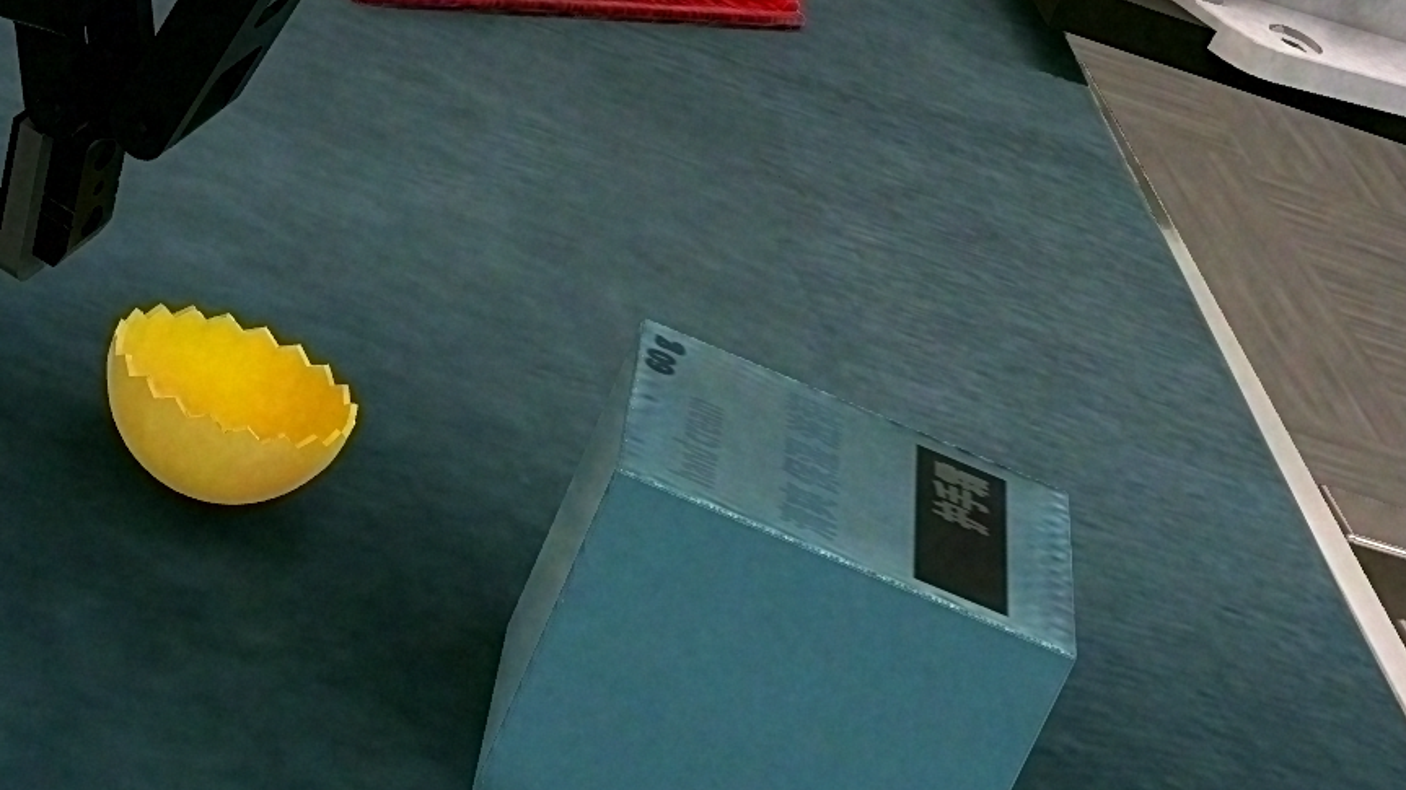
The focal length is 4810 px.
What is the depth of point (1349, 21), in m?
1.369
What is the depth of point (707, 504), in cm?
81.6
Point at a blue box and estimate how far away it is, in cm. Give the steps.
Position in the image: (781, 681)
Endpoints: (541, 549), (1029, 750)
Size in the image = √((1029 - 541)² + (750 - 549)²) = 528 px
Physical size ≈ 9.7 cm
Depth = focal length × physical size / size in the image = 4810 × 9.7 / 528 = 88.4 cm
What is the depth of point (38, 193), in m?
0.877
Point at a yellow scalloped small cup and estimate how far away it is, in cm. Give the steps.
Position in the image: (230, 448)
Endpoints: (107, 365), (335, 454)
Size in the image = √((335 - 107)² + (454 - 365)²) = 245 px
Physical size ≈ 4.5 cm
Depth = focal length × physical size / size in the image = 4810 × 4.5 / 245 = 88.3 cm
